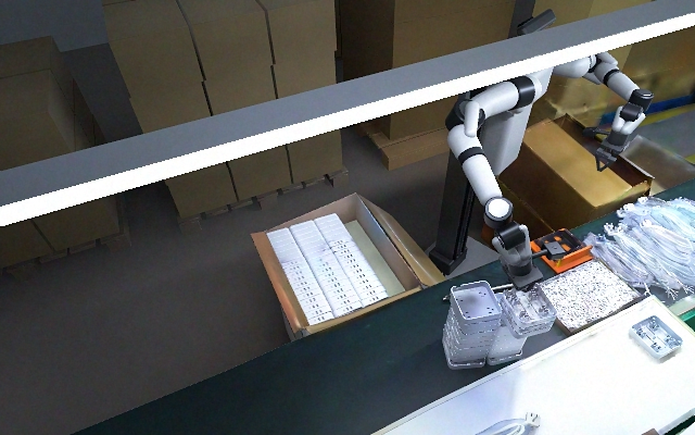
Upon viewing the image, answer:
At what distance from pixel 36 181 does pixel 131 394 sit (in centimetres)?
181.0

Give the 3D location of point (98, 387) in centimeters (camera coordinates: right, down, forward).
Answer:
(-115.0, 78.4, 210.1)

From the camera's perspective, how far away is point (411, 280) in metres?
1.629

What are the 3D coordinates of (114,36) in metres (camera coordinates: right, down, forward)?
(-1.015, -0.788, 1.984)

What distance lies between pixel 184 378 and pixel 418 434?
52.94 inches

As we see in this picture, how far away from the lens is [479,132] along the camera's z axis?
5.483 feet

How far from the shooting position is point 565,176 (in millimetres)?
1943

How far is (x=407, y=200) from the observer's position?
114.93 inches

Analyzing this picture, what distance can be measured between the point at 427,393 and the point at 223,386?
583mm

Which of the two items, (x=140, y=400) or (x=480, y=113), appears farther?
(x=140, y=400)

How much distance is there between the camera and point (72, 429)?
1.972 metres

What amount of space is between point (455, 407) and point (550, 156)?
4.163 ft

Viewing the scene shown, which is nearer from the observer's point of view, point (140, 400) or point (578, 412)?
point (578, 412)

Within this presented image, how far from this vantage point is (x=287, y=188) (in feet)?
9.434

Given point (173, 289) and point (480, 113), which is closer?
point (480, 113)

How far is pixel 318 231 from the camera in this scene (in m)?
1.819

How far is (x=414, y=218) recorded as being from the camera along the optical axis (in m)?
2.807
